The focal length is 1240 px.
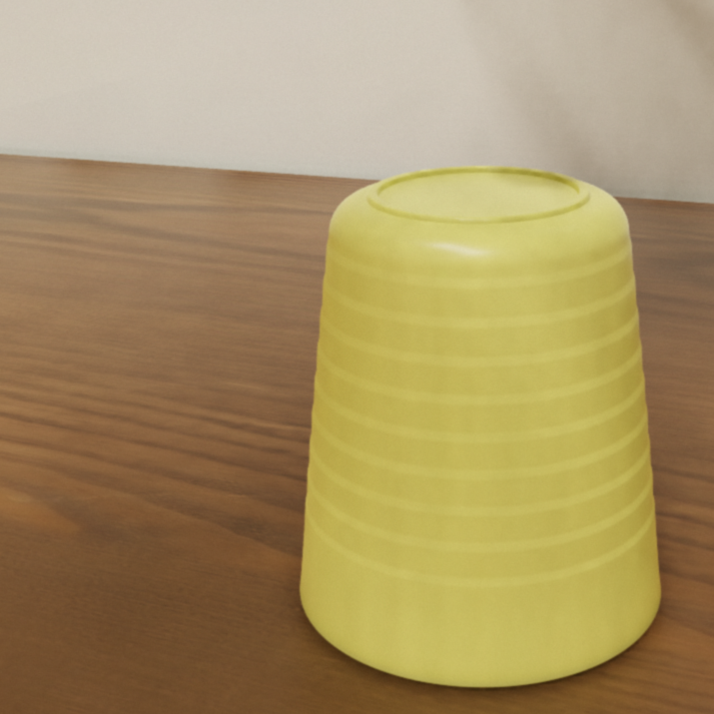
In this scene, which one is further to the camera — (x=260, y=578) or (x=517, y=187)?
(x=260, y=578)

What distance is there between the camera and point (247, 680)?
0.774 feet

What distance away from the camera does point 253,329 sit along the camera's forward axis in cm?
42.1

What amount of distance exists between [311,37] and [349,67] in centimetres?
2.4

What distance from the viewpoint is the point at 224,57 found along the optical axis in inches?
24.93

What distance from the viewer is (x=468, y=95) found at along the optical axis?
0.587 metres

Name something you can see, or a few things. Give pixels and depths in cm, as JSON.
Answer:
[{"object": "yellow cup", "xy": [473, 325], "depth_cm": 21.2}]

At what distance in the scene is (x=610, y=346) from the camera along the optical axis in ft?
0.727

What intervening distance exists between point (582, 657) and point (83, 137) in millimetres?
524

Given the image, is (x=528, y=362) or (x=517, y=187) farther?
(x=517, y=187)

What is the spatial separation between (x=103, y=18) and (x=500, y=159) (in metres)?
0.227

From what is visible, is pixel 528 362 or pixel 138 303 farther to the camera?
pixel 138 303

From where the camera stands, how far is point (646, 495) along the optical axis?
0.239m

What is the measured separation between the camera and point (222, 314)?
0.436 metres

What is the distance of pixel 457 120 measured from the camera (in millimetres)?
593

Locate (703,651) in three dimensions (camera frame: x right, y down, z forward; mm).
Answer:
(67, 57, 237)

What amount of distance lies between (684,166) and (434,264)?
1.237ft

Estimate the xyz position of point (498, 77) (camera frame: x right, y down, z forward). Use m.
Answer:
(0.066, -0.131, 0.578)
